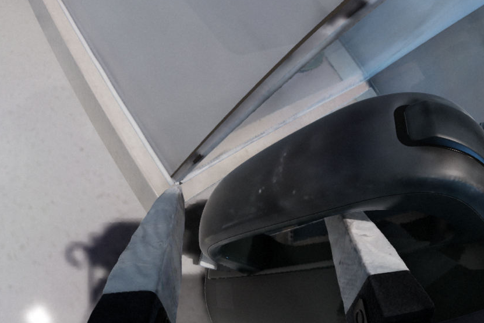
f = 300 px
I need to move sideways to line up with pixel x=265, y=66, and the move is 0.7 cm right.
The remaining forward travel before the fingers are even with pixel x=195, y=317 is 2.4 cm.
The lateral shift required before the jaws line up with pixel x=195, y=317 is 3.4 cm left.
The along-axis distance from the fingertips to pixel x=265, y=66 works out to 2.2 cm.
The gripper's remaining advance to be level with pixel x=59, y=25 is 15.6 cm.
Horizontally, pixel x=59, y=25 is offset from the gripper to the left.
